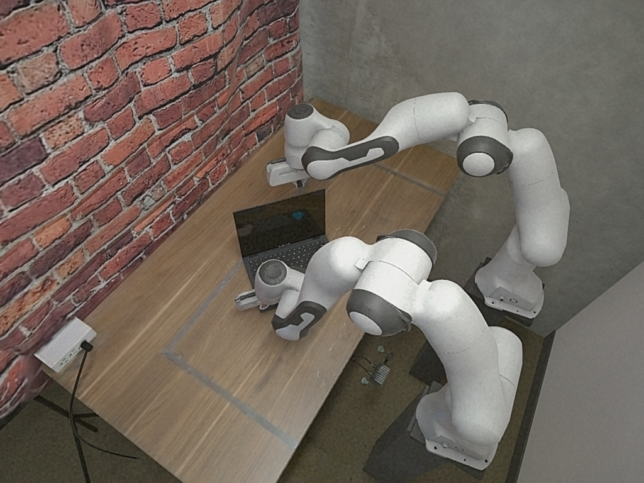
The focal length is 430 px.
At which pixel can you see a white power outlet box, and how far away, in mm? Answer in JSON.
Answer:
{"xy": [65, 352], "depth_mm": 1180}

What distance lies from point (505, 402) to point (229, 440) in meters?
0.701

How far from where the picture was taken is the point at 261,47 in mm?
1517

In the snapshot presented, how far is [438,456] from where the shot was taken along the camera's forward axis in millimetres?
1194

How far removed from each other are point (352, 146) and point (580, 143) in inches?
36.94

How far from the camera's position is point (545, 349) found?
2.199 m

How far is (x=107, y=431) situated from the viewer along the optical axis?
1.905 m

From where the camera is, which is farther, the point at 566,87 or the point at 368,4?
the point at 368,4

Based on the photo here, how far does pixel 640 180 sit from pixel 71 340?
1881mm

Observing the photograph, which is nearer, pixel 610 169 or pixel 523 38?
pixel 523 38

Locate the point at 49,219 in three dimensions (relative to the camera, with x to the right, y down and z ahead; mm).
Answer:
(-654, -52, 1027)

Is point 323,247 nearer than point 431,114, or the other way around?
point 323,247

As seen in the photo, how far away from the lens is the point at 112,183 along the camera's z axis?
1.157 meters

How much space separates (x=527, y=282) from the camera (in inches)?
51.92

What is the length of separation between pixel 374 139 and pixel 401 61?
0.759 meters

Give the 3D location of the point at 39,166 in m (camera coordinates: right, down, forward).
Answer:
(-0.625, -0.167, 0.948)

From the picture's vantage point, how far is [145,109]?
46.03 inches

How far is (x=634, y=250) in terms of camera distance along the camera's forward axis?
1664mm
